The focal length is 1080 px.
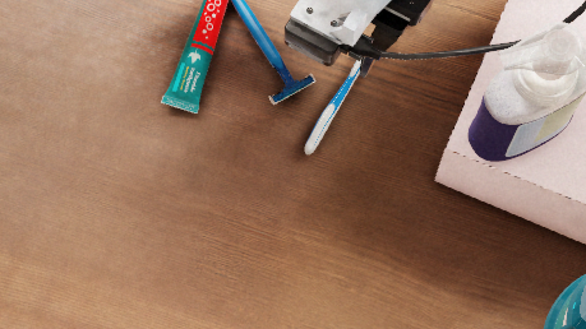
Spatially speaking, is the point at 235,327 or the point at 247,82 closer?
the point at 235,327

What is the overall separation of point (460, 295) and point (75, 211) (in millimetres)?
339

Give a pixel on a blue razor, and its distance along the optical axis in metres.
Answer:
(275,55), 0.954 metres

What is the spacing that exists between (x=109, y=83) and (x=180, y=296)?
0.21m

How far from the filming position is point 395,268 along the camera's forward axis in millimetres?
917

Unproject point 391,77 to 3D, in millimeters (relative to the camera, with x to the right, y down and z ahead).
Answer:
(88, -78, 965)

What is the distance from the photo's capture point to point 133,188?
3.102 ft

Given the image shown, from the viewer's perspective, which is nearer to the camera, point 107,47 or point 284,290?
point 284,290

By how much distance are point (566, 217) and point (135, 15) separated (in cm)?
42.4

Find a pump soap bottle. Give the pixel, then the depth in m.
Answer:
(498,134), 0.780 m

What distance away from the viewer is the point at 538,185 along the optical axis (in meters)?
0.84

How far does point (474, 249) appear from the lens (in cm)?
91.9

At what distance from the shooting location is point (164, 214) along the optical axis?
0.94m

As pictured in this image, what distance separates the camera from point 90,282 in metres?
0.92

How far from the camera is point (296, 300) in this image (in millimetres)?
912

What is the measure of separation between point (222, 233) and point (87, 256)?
11.9 centimetres

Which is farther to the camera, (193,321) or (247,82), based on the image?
(247,82)

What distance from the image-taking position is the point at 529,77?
72.5 centimetres

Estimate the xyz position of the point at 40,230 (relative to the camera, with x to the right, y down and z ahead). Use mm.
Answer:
(-222, 58, 938)
